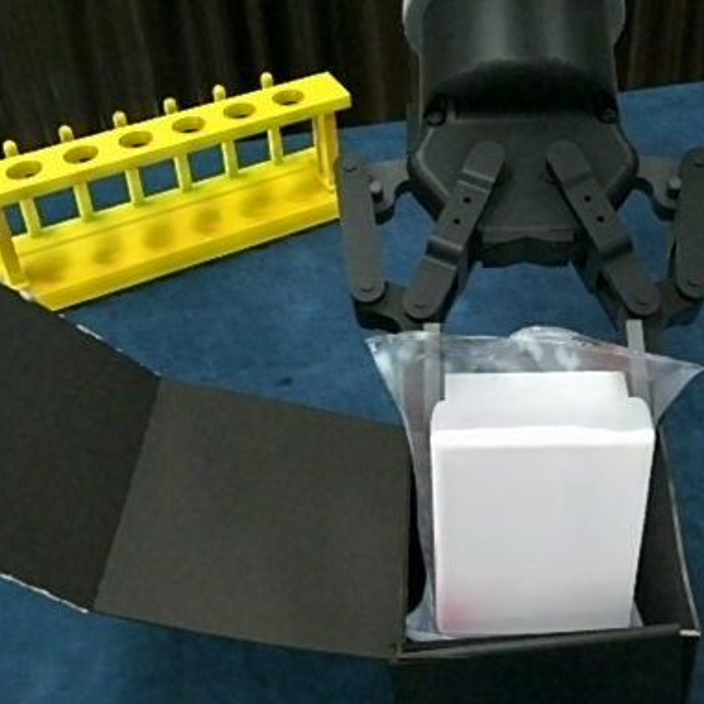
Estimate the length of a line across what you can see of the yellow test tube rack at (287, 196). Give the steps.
Real size ~ 9.2 cm
Edge pixels: (148, 120), (187, 265)
Size in the image = sqrt((187 - 148)**2 + (265 - 120)**2) = 150 px
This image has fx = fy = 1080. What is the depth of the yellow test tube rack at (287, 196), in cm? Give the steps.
Depth = focal length * real size / size in the image = 1080 * 9.2 / 150 = 66.2 cm
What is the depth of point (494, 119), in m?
0.40
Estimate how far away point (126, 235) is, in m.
0.68
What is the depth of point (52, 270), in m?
0.65
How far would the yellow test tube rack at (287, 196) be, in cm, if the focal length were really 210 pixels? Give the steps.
Depth = focal length * real size / size in the image = 210 * 9.2 / 150 = 12.9 cm
